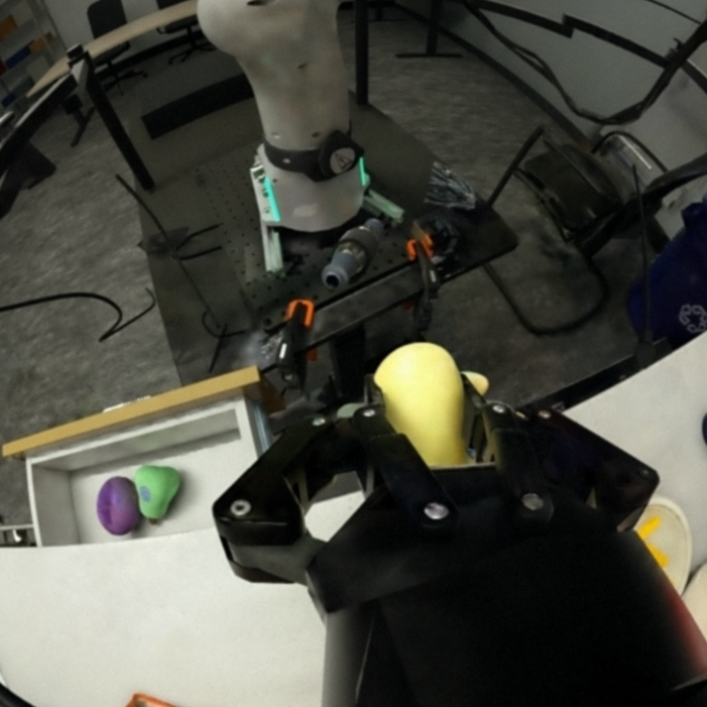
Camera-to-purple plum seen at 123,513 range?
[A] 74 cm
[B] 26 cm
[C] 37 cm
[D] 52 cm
C
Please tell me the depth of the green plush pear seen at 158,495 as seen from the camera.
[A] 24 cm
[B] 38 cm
B
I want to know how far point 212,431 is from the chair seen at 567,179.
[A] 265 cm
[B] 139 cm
B
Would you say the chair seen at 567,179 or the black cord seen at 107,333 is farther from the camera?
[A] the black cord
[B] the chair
B
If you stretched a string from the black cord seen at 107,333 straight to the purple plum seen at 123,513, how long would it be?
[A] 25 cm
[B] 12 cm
A
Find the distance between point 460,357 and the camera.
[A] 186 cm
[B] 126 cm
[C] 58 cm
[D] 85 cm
B
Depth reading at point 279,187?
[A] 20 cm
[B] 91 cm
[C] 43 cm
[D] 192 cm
C
